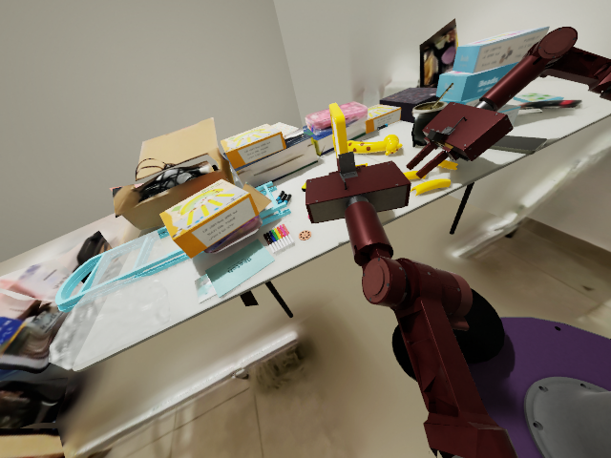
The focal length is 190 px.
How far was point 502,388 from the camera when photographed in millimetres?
488

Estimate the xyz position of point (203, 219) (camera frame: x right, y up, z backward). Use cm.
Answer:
(-22.3, 2.0, -41.1)

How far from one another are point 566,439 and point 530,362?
0.163 metres

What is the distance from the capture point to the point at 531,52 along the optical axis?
0.385 meters

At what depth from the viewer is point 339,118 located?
34.7 cm

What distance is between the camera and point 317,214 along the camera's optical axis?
1.038ft

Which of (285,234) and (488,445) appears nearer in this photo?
(488,445)

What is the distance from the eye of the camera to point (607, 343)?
501mm

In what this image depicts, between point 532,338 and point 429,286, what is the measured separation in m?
0.698

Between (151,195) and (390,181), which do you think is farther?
(151,195)

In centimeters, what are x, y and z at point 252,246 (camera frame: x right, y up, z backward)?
(-13.8, -4.6, -48.8)

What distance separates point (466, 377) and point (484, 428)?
0.100 feet

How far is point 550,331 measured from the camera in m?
0.544

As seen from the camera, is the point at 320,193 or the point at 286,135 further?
the point at 286,135

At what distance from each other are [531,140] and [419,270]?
2.174 ft

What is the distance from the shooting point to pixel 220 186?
1.734 ft

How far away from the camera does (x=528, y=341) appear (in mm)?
541
